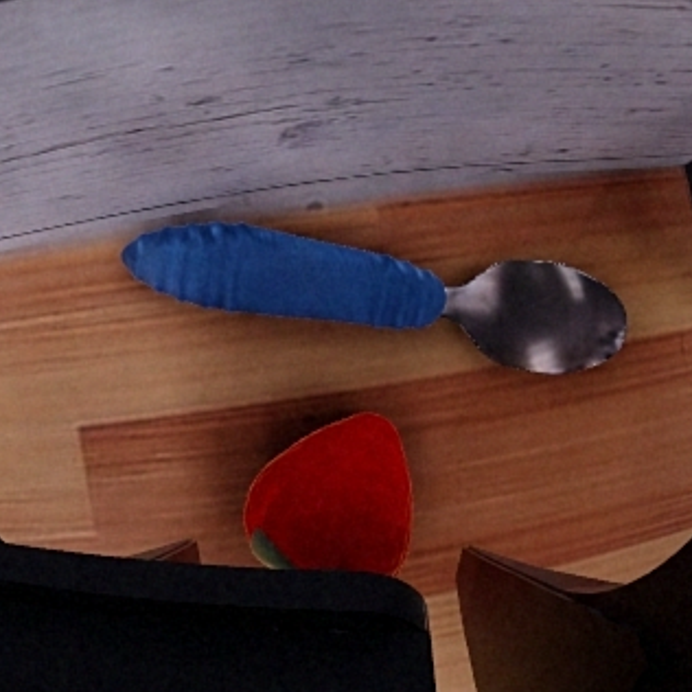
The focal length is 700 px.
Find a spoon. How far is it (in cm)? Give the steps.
Position in the image: (548, 314)
Opposite edges: (122, 247), (626, 331)
Apparent size = sqrt((626 - 122)^2 + (331 - 247)^2) = 511 px
Real size ≈ 13.8 cm
Distance = focal length * real size / apparent size = 700 * 13.8 / 511 = 18.9 cm
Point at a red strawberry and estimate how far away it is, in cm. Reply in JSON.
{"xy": [303, 500], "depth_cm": 14.8}
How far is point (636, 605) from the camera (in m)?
0.070
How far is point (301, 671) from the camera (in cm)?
3.5
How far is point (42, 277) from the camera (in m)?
0.185
